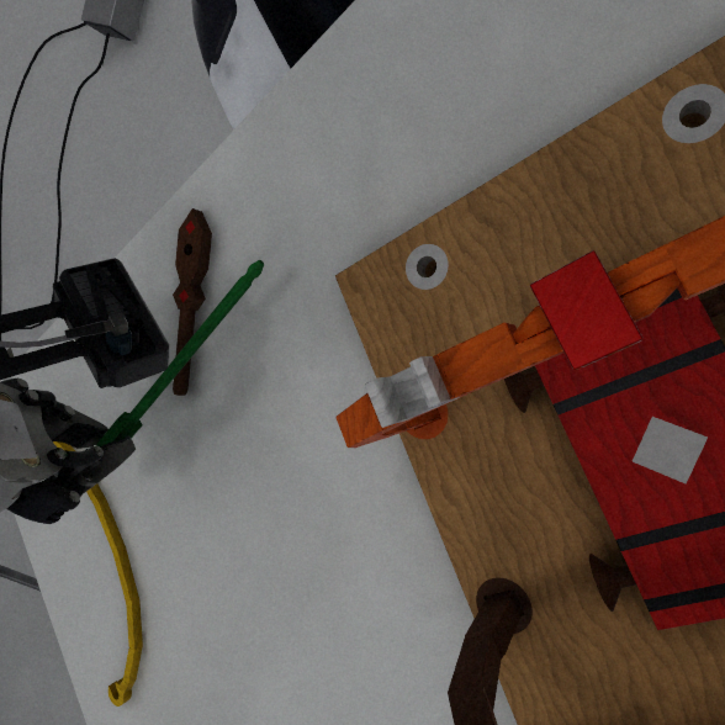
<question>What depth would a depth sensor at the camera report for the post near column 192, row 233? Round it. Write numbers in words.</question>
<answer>Thirty-seven centimetres.</answer>
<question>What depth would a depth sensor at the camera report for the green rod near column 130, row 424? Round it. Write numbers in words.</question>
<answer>Thirty-seven centimetres.</answer>
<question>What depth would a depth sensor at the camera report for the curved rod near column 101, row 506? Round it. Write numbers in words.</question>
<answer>Forty-three centimetres.</answer>
